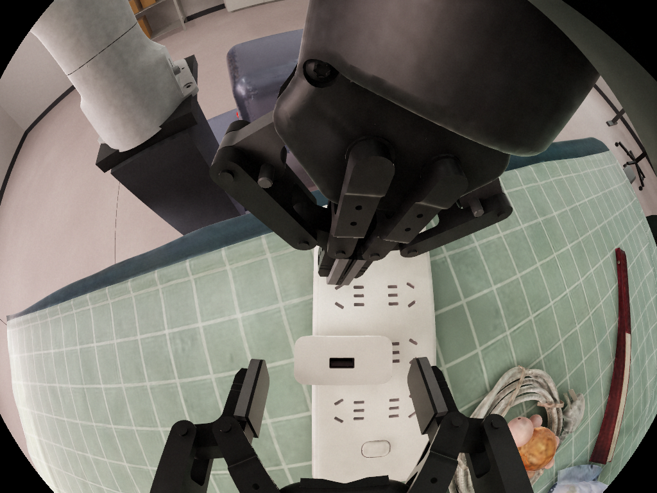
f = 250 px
Is it the grey coiled power cord located at (554, 402) or the white charger located at (349, 351) that's farther from the camera?

the grey coiled power cord

distance from camera to the surface at (293, 219)?

approx. 3.8 inches

what depth is the surface at (186, 209) at

approx. 16.7 inches

Say which is more distant from the camera: the surface at (111, 110) or the surface at (432, 248).

the surface at (111, 110)

Tell me the distance from the camera to the surface at (356, 393).

approx. 6.1 inches

